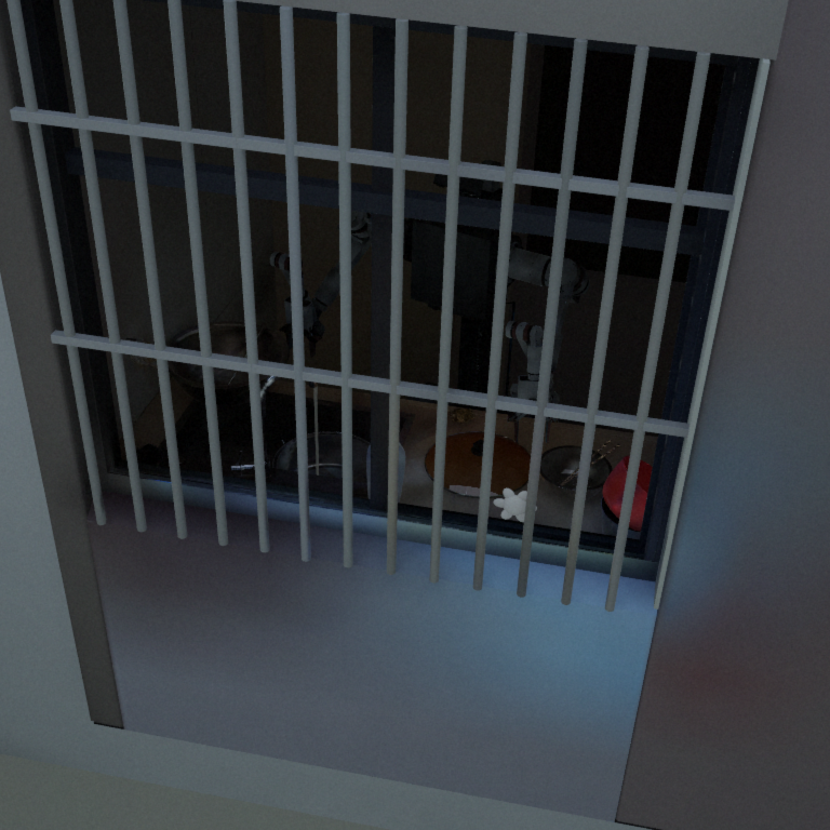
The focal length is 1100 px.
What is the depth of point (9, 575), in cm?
298.4
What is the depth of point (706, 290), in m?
2.249
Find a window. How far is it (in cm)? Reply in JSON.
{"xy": [710, 268], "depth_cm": 221.9}
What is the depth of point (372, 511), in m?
2.761
